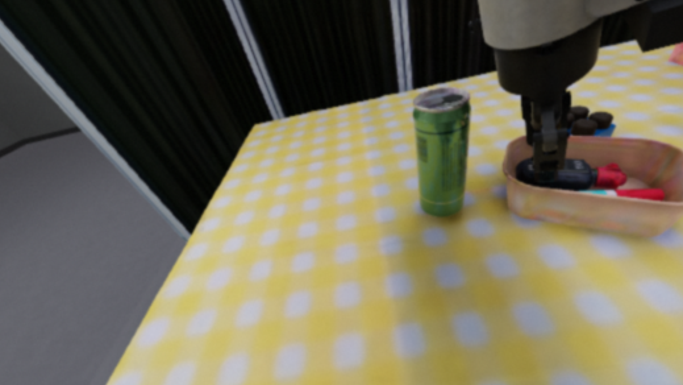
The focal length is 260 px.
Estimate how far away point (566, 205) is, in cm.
27.5
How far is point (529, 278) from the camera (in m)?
0.256
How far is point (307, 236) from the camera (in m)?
0.358
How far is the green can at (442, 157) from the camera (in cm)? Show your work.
Physical size: about 14.9 cm
Opposite edges: (442, 88), (442, 217)
Size in the image = 217 - 88 = 129 px
Distance from the camera = focal length * physical size / size in the image = 260 * 14.9 / 129 = 30.0 cm
